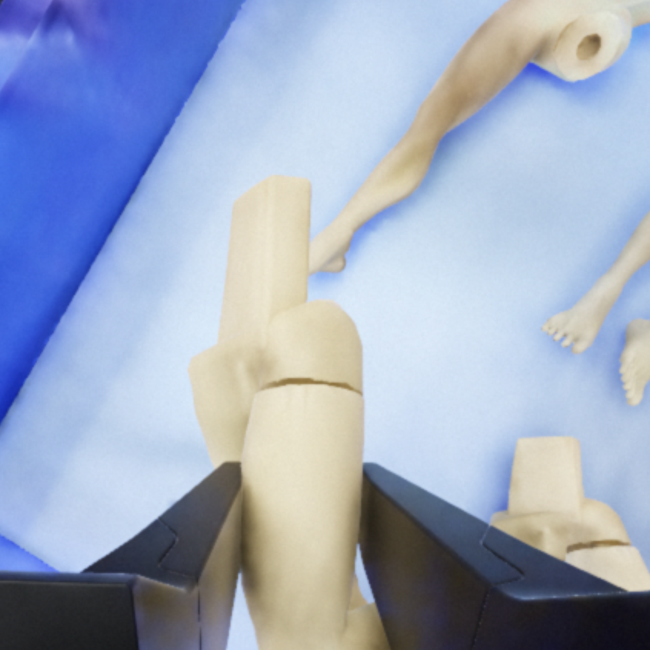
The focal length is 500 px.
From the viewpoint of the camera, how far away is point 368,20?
0.295 m

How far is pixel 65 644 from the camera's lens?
3.0cm

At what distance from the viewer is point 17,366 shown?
21.3 cm

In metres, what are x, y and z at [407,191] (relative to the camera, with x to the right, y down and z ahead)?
(0.027, -0.051, 0.262)

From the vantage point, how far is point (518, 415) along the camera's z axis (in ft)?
0.849

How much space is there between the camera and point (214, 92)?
0.274 m

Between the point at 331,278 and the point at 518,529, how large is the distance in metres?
0.140

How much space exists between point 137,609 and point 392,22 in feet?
1.015

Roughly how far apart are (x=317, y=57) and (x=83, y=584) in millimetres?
292

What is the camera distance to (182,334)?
24.0 cm

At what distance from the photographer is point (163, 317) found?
241 millimetres

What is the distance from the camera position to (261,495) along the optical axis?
0.286ft

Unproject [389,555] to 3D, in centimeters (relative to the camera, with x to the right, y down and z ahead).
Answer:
(0.9, 4.1, 8.3)

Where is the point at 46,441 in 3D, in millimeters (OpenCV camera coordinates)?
(-143, 60, 214)

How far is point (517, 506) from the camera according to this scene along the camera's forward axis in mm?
230
